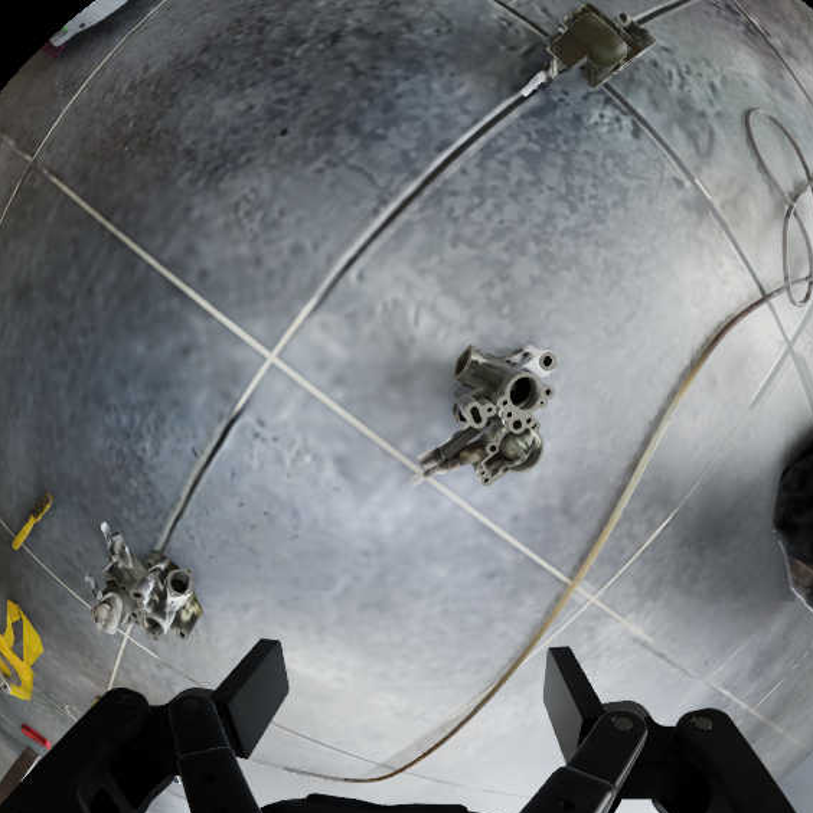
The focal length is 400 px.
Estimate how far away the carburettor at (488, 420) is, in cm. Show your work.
Actual span ≈ 7.7 cm
Endpoints: (451, 408), (541, 438)
Span in pixels = √((541 − 451)² + (438 − 408)²) = 95 px
Depth = focal length × actual span / span in pixels = 400 × 7.7 / 95 = 32.4 cm
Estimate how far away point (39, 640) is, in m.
0.349
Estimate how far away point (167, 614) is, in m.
0.304
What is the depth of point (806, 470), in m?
0.373
